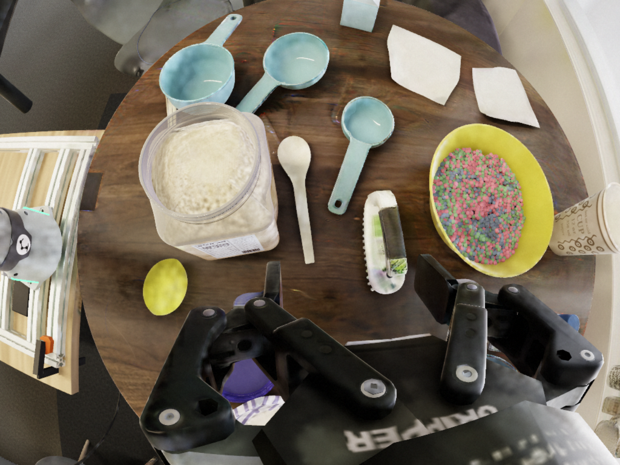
I wonder if the yellow bowl @ <470, 134> is further away from the camera than the cream flat sheet @ <438, 77>. Yes or no?
no

I wonder if the spot at <403, 128> is further away from the camera than the spot at <592, 158>. Yes or no?
no

I wonder if the large wooden spoon @ <290, 148> is further away from the camera than the lemon @ <160, 288>. Yes or no?
yes

